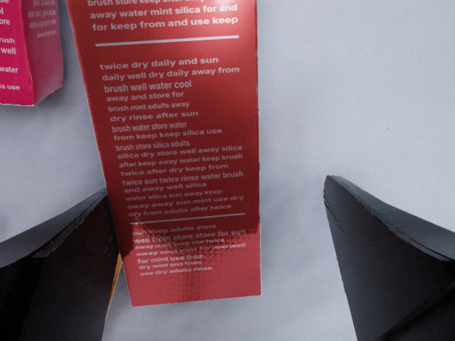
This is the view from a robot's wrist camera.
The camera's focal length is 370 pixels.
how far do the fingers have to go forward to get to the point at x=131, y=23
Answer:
1.5 cm
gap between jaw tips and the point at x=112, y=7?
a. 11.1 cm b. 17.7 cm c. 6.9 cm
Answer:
c
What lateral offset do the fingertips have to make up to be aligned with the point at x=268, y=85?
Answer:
Right: 2.0 cm
